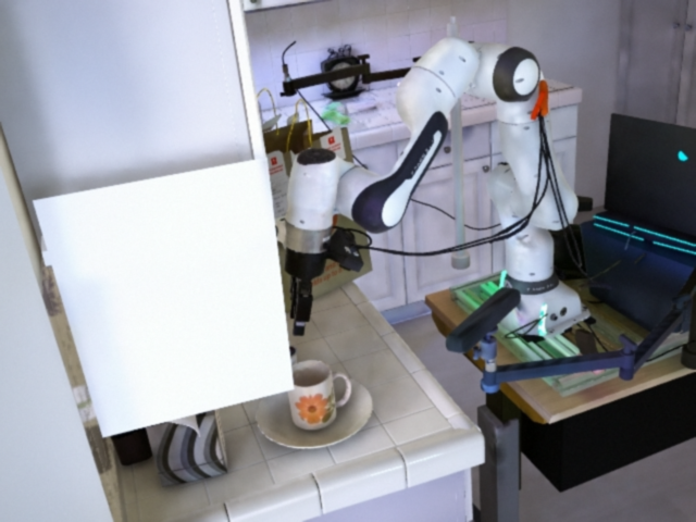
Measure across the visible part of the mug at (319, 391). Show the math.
Actual span ≈ 12.1 cm
Edge pixels: (319, 361), (319, 428)
Apparent span = 428 − 361 = 67 px
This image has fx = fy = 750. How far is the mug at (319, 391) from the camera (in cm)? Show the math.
Depth = focal length × actual span ÷ apparent span = 750 × 12.1 ÷ 67 = 135.4 cm
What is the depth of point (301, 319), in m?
1.39
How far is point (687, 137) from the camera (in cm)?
168.9
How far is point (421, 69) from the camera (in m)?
1.41
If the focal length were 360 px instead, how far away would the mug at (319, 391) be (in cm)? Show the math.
Depth = focal length × actual span ÷ apparent span = 360 × 12.1 ÷ 67 = 65.0 cm
